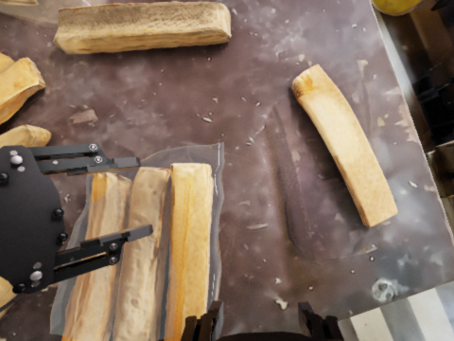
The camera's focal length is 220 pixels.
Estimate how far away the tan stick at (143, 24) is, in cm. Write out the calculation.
Real size ≈ 18.7 cm
Edge pixels: (56, 32), (230, 18)
Apparent size = √((230 - 56)² + (32 - 18)²) = 175 px
Distance = focal length × real size / apparent size = 220 × 18.7 / 175 = 23.5 cm
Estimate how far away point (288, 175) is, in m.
0.257
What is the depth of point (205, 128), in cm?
25.9
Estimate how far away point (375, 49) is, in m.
0.266
